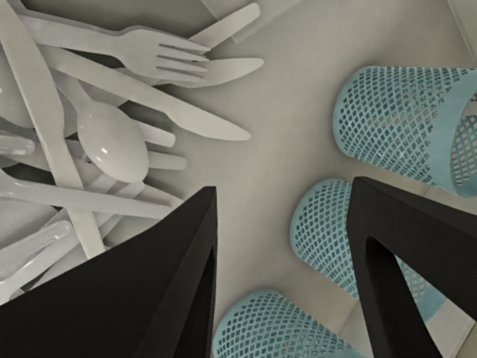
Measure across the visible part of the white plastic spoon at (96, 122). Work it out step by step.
Real size ≈ 2.8 cm
Edge pixels: (77, 132), (121, 110)
Size in the image = √((121 - 77)² + (132 - 110)²) = 49 px
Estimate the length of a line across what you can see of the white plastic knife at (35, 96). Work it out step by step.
Real size ≈ 1.6 cm
Edge pixels: (24, 101), (56, 89)
Size in the image = √((56 - 24)² + (101 - 89)²) = 34 px
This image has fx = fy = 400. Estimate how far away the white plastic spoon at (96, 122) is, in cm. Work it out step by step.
Distance = focal length · real size / size in the image = 400 · 2.8 / 49 = 22.9 cm
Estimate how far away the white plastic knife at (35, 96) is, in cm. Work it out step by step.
Distance = focal length · real size / size in the image = 400 · 1.6 / 34 = 18.8 cm
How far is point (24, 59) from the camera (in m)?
0.196
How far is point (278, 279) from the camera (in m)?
0.370
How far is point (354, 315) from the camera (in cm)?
45.2
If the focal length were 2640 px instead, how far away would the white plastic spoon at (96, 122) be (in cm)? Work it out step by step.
Distance = focal length · real size / size in the image = 2640 · 2.8 / 49 = 150.9 cm
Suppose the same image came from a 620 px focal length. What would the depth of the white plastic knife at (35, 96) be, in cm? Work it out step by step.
Distance = focal length · real size / size in the image = 620 · 1.6 / 34 = 29.2 cm
